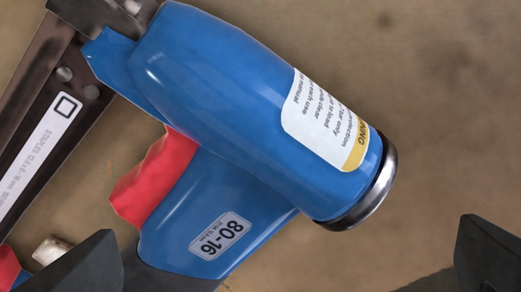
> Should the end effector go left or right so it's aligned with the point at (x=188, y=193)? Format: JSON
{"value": "left"}
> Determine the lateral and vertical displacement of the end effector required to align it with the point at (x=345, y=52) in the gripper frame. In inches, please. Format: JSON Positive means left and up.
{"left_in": -1.0, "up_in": 0.4}
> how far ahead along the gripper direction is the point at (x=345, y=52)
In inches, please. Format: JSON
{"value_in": 3.6}
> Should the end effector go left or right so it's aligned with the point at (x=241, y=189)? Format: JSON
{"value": "left"}
